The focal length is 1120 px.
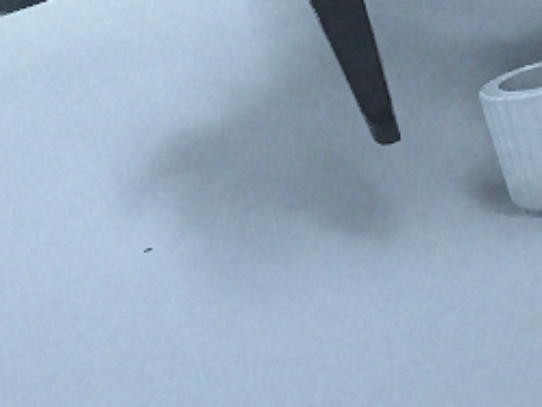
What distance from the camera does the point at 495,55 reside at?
0.242m

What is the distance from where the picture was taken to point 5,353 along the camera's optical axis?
15.8cm

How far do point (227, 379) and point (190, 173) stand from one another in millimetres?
102

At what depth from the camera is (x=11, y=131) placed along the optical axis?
0.342 meters

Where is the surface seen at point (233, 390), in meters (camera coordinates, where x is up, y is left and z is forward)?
(-0.021, 0.004, 0.124)

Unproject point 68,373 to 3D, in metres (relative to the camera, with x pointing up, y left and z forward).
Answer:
(-0.022, 0.026, 0.144)

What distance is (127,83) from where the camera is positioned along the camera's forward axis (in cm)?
36.2

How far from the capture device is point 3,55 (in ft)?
1.908

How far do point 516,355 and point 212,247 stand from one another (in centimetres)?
7.2

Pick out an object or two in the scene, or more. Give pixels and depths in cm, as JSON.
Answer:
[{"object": "white tube cap", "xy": [530, 109], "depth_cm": 14.0}]

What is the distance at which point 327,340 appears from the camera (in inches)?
5.10

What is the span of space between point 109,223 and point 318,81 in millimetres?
84

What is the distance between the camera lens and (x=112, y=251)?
19.0 cm

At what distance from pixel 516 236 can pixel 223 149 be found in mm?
103

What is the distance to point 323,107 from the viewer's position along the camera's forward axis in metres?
0.245
